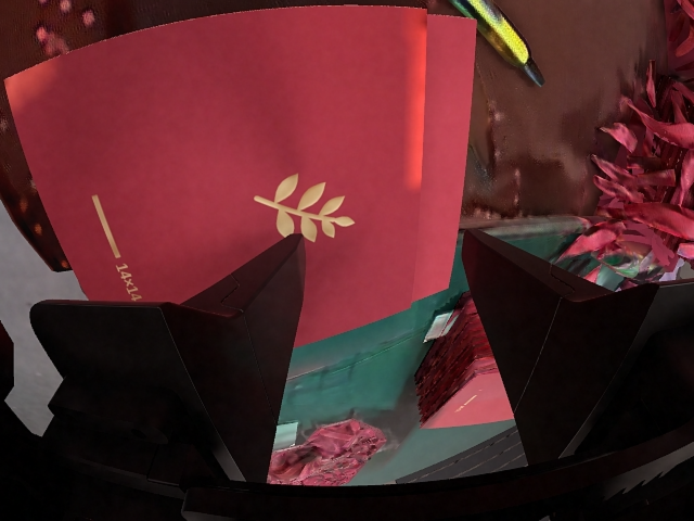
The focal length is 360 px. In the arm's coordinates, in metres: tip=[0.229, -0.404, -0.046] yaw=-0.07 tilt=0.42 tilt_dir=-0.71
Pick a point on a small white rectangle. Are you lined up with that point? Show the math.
Small white rectangle: pixel (437, 326)
Where the gripper would land: (350, 196)
Gap right in the image ≈ 0.095 m
Gap up in the image ≈ -0.191 m
Image right, in the arm's axes = (cos(yaw), sin(yaw)) = (cos(-0.07), sin(-0.07)) = (0.998, -0.070)
Image up, in the arm's axes = (-sin(yaw), cos(yaw)) = (0.070, 0.998)
Move = gap right · image right + gap up · image up = 0.095 · (0.998, -0.070) + (-0.191) · (0.070, 0.998) = (0.081, -0.197) m
Target = tip + move = (0.229, -0.404) + (0.081, -0.197) = (0.310, -0.601) m
Distance to move = √(0.081² + (-0.197)²) = 0.213 m
Lined up (within 0.02 m)? 0.213 ≥ 0.02, so no
